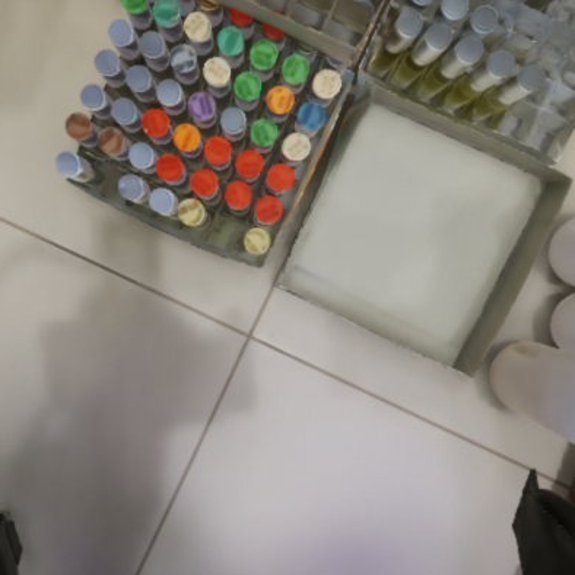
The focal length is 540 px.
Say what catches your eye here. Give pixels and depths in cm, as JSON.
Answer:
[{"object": "empty gray box lid", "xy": [429, 253], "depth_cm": 40.6}, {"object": "glass vial", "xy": [380, 66], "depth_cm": 37.0}]

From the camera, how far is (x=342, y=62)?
314 mm

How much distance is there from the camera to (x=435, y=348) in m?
0.411

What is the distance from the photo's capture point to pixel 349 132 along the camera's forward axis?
388 millimetres

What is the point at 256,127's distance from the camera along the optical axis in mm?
310

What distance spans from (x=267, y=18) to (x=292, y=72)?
3.2 cm

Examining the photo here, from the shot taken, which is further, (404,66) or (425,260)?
(425,260)

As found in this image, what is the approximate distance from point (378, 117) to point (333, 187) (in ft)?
0.194

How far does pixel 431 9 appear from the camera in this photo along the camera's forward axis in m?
0.382

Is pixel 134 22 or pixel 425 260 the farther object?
pixel 425 260

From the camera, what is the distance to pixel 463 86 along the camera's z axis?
0.360 metres

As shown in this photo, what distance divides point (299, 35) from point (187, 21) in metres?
0.065

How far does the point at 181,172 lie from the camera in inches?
12.34

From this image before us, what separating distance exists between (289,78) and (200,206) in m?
0.090

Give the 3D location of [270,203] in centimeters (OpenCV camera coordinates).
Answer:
(-1.1, -4.9, 31.4)

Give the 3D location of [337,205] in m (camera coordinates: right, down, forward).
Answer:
(0.035, -0.060, 0.398)

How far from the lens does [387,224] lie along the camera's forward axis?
0.402 metres
